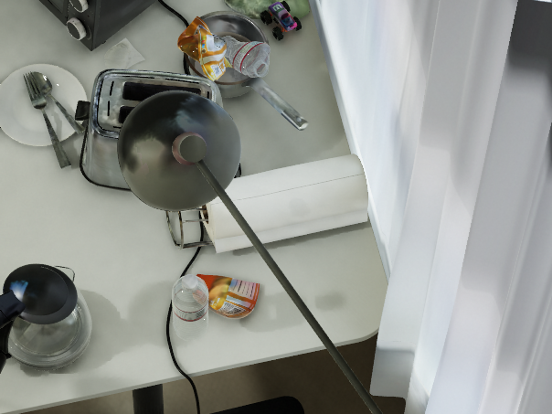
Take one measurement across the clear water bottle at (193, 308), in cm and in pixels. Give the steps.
Actual size ≈ 6.1 cm
Edge pixels: (172, 308), (208, 308)
Size in pixels = 208 − 172 = 36 px
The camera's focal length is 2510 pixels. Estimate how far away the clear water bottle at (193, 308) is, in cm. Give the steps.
Depth = focal length × actual size ÷ size in pixels = 2510 × 6.1 ÷ 36 = 425.3 cm
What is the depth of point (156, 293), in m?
4.472
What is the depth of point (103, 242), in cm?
451.1
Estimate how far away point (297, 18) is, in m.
4.705
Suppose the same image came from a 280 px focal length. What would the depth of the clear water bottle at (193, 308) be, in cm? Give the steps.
Depth = focal length × actual size ÷ size in pixels = 280 × 6.1 ÷ 36 = 47.4 cm
